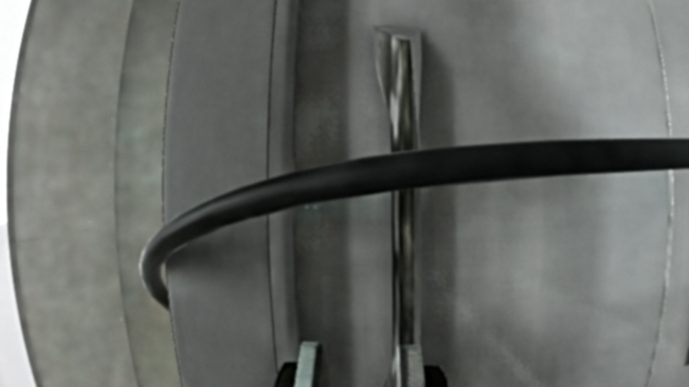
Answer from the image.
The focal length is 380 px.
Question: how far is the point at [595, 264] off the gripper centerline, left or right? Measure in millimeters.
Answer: right: 108mm

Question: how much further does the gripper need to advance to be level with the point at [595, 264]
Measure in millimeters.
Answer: 48mm

